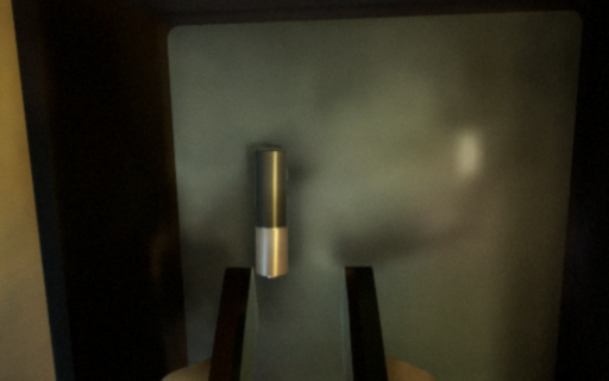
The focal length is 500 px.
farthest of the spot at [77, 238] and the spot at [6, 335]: spot at [6, 335]
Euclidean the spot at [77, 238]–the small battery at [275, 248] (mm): 61
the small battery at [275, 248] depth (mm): 166
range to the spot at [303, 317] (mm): 180
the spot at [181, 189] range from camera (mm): 174
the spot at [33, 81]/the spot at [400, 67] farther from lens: spot at [400, 67]
